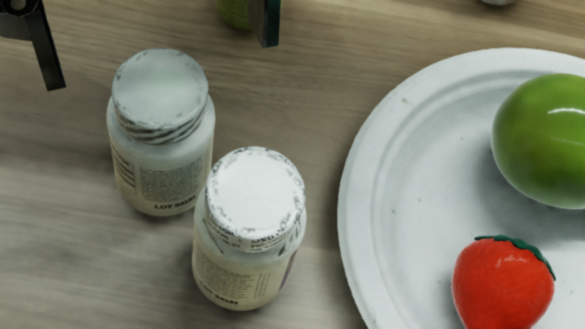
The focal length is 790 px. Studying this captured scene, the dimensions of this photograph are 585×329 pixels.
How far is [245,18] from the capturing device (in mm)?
432

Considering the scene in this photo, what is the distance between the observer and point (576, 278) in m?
0.40

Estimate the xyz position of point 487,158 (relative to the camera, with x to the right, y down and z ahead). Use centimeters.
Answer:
(10.4, -0.3, 42.2)

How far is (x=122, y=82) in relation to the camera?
32.1 cm

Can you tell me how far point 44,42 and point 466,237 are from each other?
226 mm

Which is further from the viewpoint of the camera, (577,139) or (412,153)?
(412,153)

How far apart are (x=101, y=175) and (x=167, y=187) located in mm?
53

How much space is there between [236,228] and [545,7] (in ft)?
0.91

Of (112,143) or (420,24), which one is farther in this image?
(420,24)

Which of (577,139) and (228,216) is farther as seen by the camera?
(577,139)

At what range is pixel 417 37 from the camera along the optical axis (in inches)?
17.95

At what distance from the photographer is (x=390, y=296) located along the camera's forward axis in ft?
1.19

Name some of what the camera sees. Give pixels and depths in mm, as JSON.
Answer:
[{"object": "red toy", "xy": [506, 270], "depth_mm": 347}]

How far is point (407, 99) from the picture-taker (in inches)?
16.11

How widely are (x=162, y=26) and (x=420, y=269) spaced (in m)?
0.19

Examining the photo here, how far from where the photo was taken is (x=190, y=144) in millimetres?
333

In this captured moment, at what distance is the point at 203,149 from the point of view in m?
0.34

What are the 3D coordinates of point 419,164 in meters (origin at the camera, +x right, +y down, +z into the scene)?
(0.066, 0.000, 0.416)
